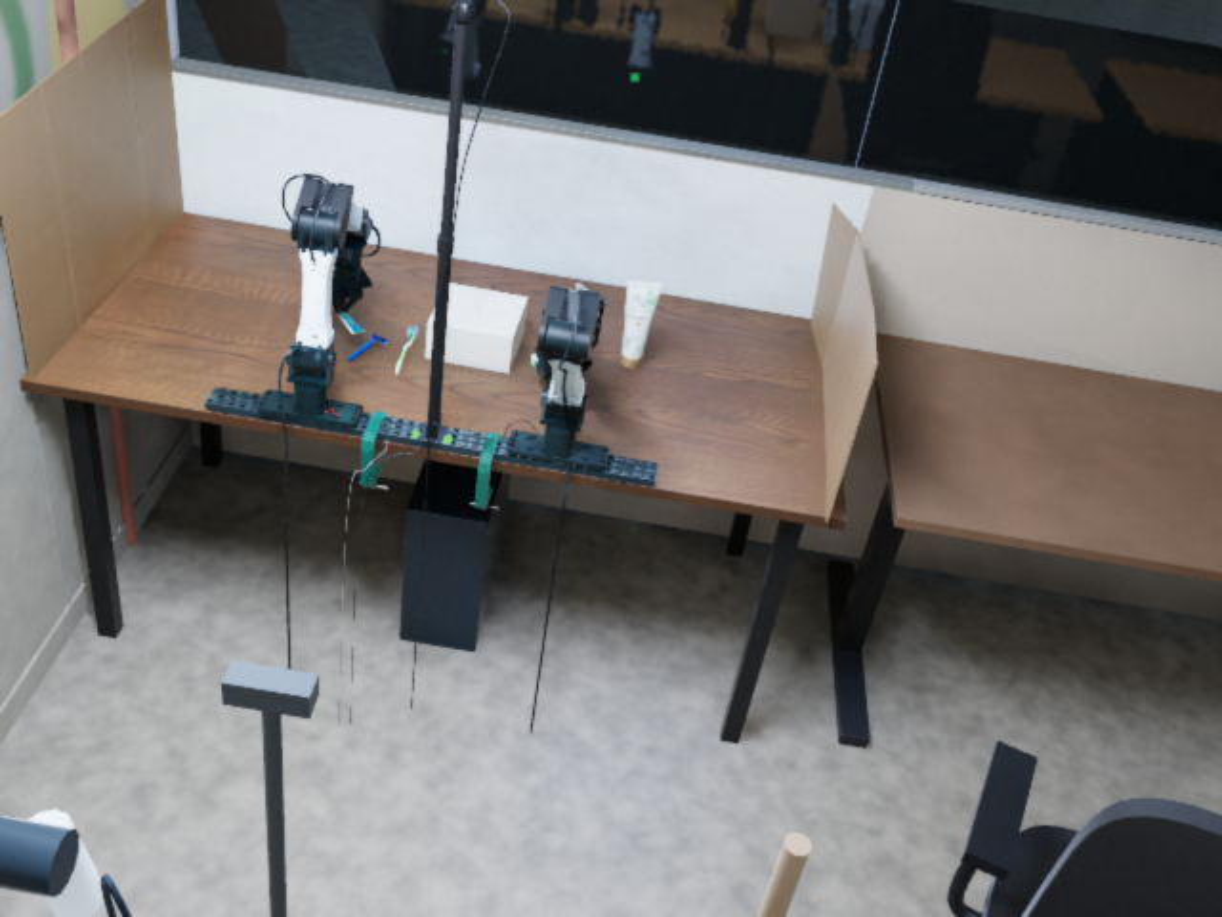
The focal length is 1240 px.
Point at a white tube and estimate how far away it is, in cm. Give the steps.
Pixel: (634, 325)
Endpoints: (636, 359), (645, 283)
Span in the image = sqrt((645 - 636)^2 + (359 - 283)^2) = 77 px
True span: about 17.9 cm
Depth = focal length * true span / span in the image = 1240 * 17.9 / 77 = 288.3 cm
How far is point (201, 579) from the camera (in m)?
3.144
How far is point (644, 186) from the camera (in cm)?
297.1
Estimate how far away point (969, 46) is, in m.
2.745
